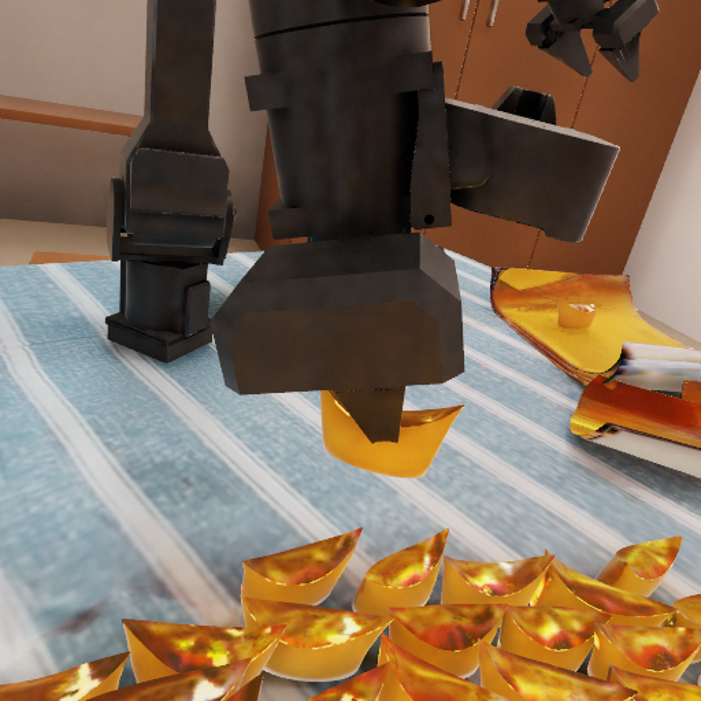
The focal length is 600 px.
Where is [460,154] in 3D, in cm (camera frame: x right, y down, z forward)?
(3.4, -6.1, 18.4)

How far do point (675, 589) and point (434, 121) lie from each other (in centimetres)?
30.7

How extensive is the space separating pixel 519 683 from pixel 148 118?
39.2 centimetres

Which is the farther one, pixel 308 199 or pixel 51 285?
pixel 51 285

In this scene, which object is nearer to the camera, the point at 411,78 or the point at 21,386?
the point at 411,78

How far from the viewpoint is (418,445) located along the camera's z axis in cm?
25.2

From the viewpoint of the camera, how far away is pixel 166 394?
0.43 m

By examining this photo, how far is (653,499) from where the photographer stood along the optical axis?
42.3 cm

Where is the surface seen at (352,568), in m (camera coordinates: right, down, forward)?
(0.001, 0.114, 0.312)

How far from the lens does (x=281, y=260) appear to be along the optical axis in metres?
0.16

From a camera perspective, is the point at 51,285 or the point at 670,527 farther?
the point at 51,285

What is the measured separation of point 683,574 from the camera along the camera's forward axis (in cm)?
35.5

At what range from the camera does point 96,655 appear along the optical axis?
24.4cm

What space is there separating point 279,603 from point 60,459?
0.567ft

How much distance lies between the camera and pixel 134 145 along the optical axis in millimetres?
398

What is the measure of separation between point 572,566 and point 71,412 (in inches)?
12.82

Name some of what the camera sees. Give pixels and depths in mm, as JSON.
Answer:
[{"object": "orange foil sheet", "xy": [668, 426], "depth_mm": 512}, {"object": "amber boat-shaped shell", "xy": [419, 453], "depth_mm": 254}]

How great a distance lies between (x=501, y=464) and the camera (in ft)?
1.41
